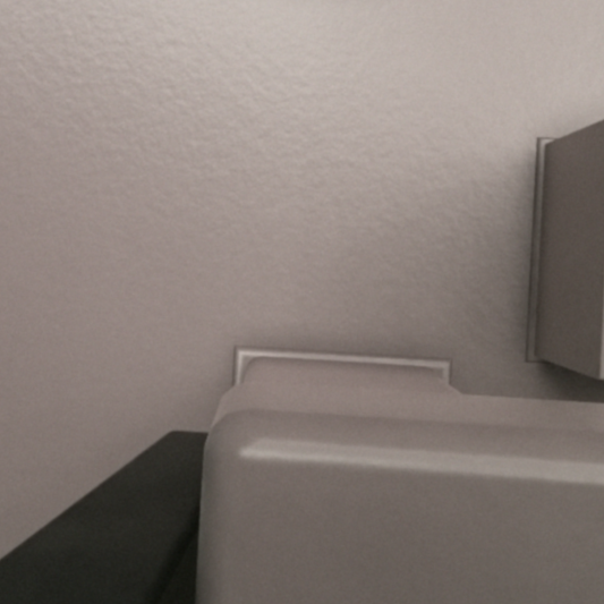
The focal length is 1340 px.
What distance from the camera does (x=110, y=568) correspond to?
0.251 ft

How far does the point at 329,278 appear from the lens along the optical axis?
0.208 metres

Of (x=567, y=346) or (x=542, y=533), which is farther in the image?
(x=567, y=346)

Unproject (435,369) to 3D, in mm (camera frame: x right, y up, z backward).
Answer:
(20, -10, -207)

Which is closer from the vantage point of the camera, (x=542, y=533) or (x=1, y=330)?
(x=542, y=533)

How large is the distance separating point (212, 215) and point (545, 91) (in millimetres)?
55

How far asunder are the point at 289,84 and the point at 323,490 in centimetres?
14.5

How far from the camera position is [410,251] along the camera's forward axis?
0.684 ft

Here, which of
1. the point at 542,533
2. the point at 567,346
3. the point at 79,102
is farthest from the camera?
the point at 79,102

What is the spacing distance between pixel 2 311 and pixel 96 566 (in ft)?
0.446

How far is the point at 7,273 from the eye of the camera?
0.207m

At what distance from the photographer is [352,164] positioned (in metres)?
0.208

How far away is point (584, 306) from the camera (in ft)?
0.581

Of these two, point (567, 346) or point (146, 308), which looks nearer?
point (567, 346)

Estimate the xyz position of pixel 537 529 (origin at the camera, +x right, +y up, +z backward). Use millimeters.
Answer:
(12, -11, -69)

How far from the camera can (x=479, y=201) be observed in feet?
0.684

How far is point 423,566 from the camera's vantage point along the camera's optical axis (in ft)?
0.226

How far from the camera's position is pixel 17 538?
208 mm

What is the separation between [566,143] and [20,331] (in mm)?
87

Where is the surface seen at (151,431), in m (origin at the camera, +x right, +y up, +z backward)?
(-0.023, -0.020, -0.208)

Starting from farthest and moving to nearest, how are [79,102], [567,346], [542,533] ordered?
[79,102] → [567,346] → [542,533]

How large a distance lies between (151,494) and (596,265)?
0.097m
